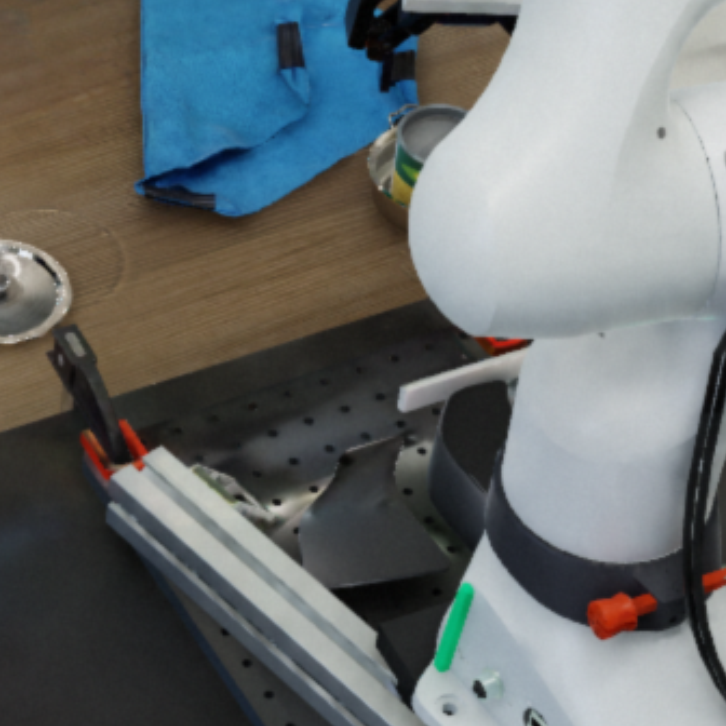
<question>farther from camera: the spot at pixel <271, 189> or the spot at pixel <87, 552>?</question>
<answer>spot at pixel <271, 189></answer>
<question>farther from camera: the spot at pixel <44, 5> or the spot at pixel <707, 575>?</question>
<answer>spot at pixel <44, 5></answer>
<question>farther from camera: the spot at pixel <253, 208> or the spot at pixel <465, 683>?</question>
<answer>spot at pixel <253, 208></answer>
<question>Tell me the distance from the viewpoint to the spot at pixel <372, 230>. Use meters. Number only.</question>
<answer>2.25</answer>
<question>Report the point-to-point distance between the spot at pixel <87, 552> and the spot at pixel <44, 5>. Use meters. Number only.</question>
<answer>0.59</answer>
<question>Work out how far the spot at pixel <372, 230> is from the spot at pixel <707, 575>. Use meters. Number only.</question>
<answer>0.61</answer>
